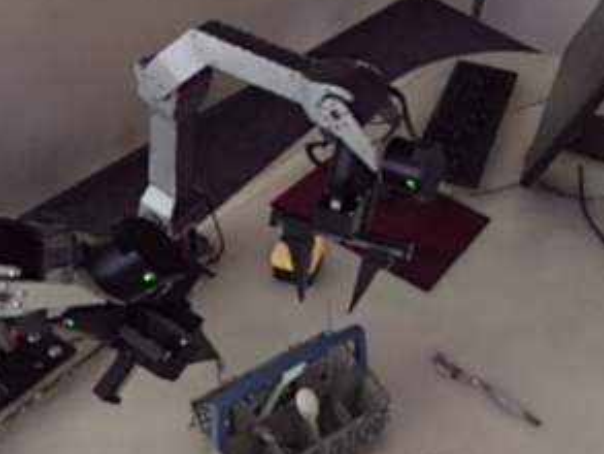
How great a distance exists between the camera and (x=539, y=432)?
98.3cm

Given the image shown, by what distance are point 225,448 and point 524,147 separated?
3.233 feet

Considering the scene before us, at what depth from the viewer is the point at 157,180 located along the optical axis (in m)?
1.045

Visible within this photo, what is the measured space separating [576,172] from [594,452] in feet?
2.330

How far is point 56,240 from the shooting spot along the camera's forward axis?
662 millimetres

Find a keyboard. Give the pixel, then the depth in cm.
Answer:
(483, 87), 161.6 cm

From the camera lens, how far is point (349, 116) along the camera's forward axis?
0.731m

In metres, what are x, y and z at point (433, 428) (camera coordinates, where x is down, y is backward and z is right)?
(0.309, -0.995, 0.201)

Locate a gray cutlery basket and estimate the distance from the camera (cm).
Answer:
(283, 422), 92.0 cm

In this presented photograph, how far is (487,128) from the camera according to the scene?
4.958 ft

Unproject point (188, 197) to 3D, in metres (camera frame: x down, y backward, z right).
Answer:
(-0.037, -1.080, -0.150)

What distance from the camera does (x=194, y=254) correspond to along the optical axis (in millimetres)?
1198

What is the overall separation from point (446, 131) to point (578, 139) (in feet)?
1.057

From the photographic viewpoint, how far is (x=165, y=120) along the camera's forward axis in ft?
3.116

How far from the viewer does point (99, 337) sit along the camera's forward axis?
0.676 m
